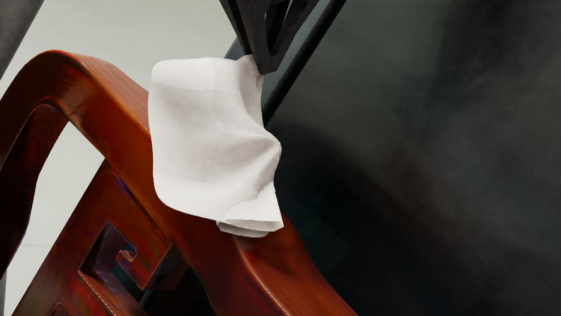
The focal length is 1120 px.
<question>Given 2100 mm, is the spot at pixel [26, 207] nearer the camera than that? Return a boolean.</question>
<answer>true</answer>
<question>What depth does the camera see the white cloth at [198, 129] at?</question>
<answer>738 mm</answer>
<question>Range to the spot at pixel [208, 308]?</question>
<answer>966 mm</answer>
<question>What's the depth to the spot at pixel [555, 27]?</question>
<answer>796 mm</answer>
<question>Tell me the distance from the viewpoint to the spot at pixel [439, 28].</question>
<answer>854 mm</answer>
<question>The spot at pixel [331, 234] — depth?</question>
<answer>896 mm</answer>
<question>Can you tell how far the spot at pixel [430, 9] is from the camera?</question>
<answer>860 mm</answer>
